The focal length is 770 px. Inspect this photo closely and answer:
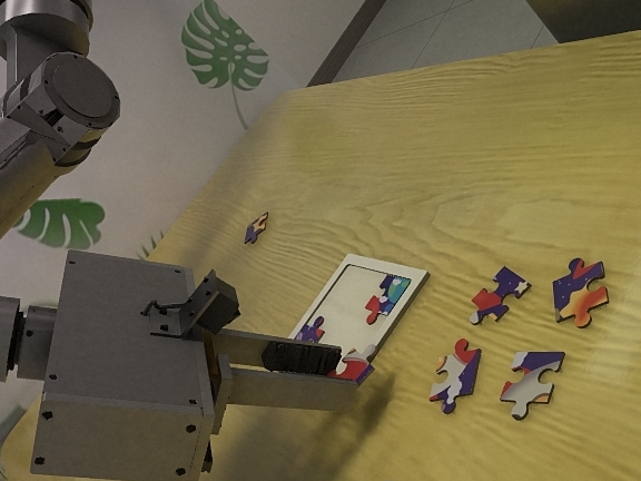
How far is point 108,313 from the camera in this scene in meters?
0.44

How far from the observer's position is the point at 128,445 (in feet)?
1.23

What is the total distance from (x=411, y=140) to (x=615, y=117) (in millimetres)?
219

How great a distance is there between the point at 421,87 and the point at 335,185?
128 mm

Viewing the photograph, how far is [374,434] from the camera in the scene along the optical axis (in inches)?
18.92

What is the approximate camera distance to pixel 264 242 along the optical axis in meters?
0.79

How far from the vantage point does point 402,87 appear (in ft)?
2.60

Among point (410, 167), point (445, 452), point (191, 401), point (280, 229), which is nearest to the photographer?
point (191, 401)

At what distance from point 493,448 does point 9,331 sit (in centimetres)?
26.2

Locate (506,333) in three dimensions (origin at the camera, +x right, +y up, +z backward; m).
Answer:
(0.108, -0.054, -0.456)

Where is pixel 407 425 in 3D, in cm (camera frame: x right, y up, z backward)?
(5.2, -11.0, -46.5)

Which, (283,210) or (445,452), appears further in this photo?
(283,210)

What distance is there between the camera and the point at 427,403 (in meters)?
0.47

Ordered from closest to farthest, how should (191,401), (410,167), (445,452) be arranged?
(191,401) → (445,452) → (410,167)

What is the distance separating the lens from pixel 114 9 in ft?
3.21

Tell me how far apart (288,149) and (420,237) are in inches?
14.21

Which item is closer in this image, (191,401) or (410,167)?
(191,401)

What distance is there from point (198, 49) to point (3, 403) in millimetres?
525

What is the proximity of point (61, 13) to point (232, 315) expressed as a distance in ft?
1.36

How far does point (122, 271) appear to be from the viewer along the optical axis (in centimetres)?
49.2

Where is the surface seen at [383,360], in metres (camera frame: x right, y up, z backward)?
(0.042, -0.080, -0.522)

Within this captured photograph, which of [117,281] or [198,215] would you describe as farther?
[198,215]

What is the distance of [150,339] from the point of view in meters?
0.43
